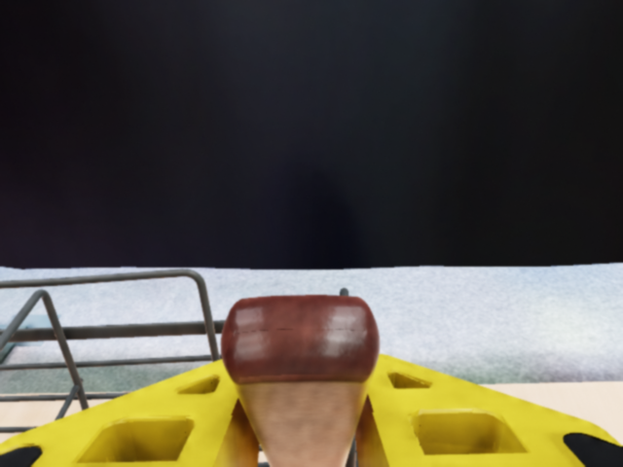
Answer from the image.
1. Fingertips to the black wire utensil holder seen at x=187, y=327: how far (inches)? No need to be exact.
Approximately 5 in.
